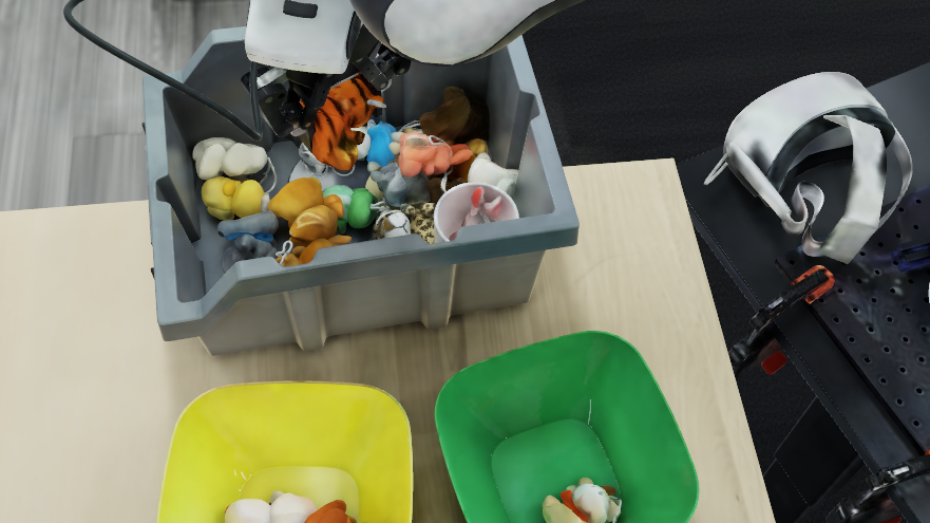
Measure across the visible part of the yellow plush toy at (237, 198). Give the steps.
Physical span ≈ 6.6 cm
Endpoints: (201, 198), (269, 198)
Span in the image = 269 − 201 = 68 px
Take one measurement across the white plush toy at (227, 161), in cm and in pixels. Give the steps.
Physical span ≈ 8.2 cm
Endpoints: (192, 153), (275, 172)
Span in the image = √((275 − 192)² + (172 − 153)²) = 85 px
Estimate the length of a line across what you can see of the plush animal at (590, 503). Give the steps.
Physical span ≈ 7.2 cm
Endpoints: (542, 503), (621, 503)
Span in the image = 621 − 542 = 79 px
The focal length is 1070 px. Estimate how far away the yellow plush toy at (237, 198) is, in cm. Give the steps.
Depth = focal length × physical span / span in the image = 1070 × 6.6 / 68 = 103.9 cm
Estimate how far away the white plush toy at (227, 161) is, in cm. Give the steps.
Depth = focal length × physical span / span in the image = 1070 × 8.2 / 85 = 103.2 cm
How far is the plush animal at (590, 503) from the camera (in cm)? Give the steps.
Depth = focal length × physical span / span in the image = 1070 × 7.2 / 79 = 97.5 cm
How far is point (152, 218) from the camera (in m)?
0.93
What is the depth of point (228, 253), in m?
1.01
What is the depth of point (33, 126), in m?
2.17
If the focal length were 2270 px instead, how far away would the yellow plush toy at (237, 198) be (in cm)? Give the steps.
Depth = focal length × physical span / span in the image = 2270 × 6.6 / 68 = 220.3 cm
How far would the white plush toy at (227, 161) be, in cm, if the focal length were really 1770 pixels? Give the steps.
Depth = focal length × physical span / span in the image = 1770 × 8.2 / 85 = 170.8 cm
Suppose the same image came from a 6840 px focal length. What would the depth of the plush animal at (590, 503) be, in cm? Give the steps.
Depth = focal length × physical span / span in the image = 6840 × 7.2 / 79 = 623.4 cm
